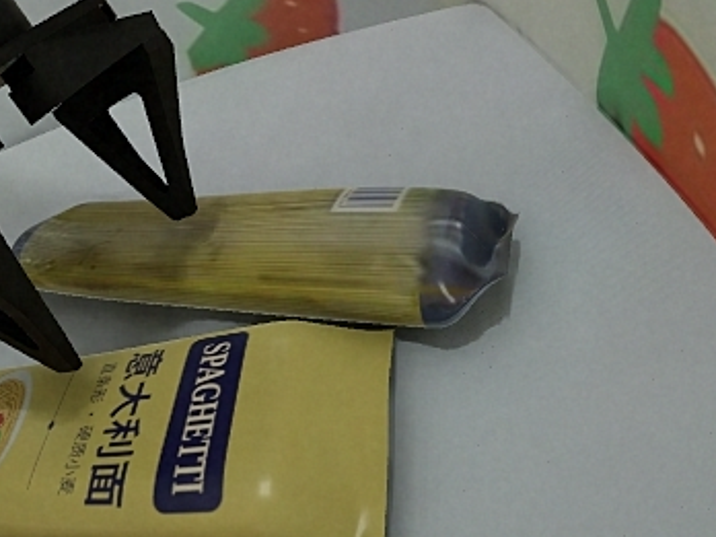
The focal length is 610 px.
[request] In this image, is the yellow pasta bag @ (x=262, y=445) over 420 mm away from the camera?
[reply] No.
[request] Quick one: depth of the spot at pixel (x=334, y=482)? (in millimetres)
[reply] About 171 mm.
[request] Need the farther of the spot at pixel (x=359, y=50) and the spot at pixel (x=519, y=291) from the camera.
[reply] I'd go with the spot at pixel (x=359, y=50).
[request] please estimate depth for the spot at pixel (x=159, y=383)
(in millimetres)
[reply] Close to 202 mm.
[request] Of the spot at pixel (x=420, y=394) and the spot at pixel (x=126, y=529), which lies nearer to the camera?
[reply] Should be the spot at pixel (x=126, y=529).
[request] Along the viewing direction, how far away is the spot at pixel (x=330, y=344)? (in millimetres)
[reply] Close to 212 mm.
